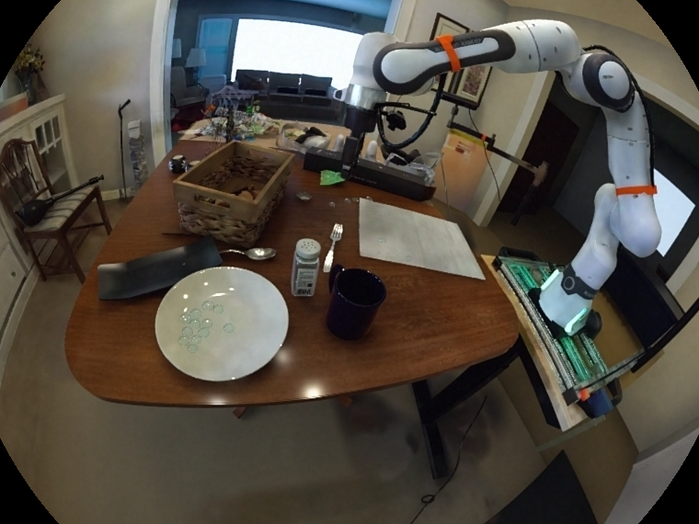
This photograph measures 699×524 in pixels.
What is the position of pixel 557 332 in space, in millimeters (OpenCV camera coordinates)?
(543, 183, 537)

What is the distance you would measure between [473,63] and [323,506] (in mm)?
1362

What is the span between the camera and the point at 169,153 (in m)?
0.835

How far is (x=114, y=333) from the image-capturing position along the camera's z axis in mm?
318

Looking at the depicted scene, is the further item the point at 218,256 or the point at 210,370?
the point at 218,256

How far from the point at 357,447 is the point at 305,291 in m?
0.872

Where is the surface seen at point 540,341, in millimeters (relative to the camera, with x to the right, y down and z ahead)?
(509, 211, 569)

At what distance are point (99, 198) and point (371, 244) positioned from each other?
185.1 cm

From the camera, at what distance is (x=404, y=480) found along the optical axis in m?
0.854

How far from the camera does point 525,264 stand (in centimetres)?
78.8

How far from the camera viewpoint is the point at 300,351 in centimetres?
40.3

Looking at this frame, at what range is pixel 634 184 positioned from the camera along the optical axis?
0.311m

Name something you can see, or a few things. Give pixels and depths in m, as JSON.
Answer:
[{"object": "long black box", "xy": [413, 187], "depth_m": 0.894}, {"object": "dark blue mug", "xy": [363, 302], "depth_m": 0.474}, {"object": "white plate", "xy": [263, 321], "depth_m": 0.413}, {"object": "dark tray", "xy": [163, 270], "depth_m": 0.433}, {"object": "side chair", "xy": [75, 202], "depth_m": 0.969}, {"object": "woven basket", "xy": [194, 186], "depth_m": 0.452}]

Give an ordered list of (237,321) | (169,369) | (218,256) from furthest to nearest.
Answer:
1. (218,256)
2. (237,321)
3. (169,369)

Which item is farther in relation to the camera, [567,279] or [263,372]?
[567,279]

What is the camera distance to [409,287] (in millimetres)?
575

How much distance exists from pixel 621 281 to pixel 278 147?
1613mm

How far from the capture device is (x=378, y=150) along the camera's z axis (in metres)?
1.313
